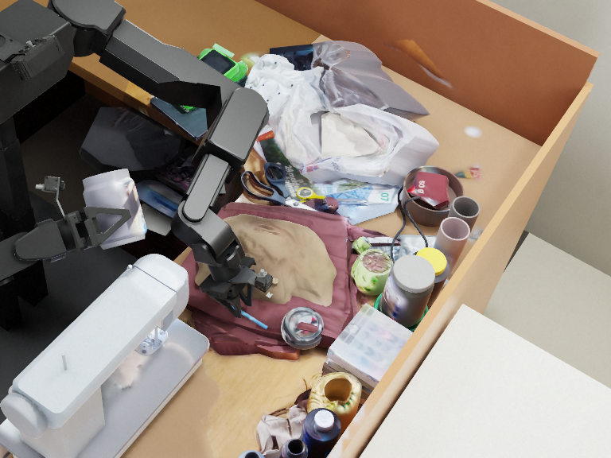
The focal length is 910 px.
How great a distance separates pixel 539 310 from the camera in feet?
9.243

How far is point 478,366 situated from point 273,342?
39.8cm

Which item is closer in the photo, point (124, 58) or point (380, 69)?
point (124, 58)

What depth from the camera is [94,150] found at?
2.237m

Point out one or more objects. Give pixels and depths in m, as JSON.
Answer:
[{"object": "grey lidded jar", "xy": [407, 316], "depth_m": 1.730}, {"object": "plastic bag", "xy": [297, 142], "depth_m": 1.970}, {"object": "white jar", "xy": [106, 190], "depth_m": 1.548}, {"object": "white sewing machine", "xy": [108, 370], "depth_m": 1.399}]

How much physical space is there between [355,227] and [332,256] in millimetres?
89

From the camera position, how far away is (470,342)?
177.1cm

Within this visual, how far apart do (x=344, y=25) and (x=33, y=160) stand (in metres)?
1.215

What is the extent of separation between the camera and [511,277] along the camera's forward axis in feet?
9.475

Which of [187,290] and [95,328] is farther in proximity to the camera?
[187,290]

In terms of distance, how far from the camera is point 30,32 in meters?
1.616

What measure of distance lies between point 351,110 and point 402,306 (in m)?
0.496

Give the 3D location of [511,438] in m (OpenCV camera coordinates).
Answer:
(0.376, 0.382, 1.649)

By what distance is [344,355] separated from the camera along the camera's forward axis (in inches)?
64.62

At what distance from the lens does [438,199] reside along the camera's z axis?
6.507ft

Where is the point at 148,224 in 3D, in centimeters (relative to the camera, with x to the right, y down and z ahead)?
(-40.6, -1.1, 234.2)

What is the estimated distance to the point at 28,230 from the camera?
2.117m

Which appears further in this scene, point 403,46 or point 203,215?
point 403,46
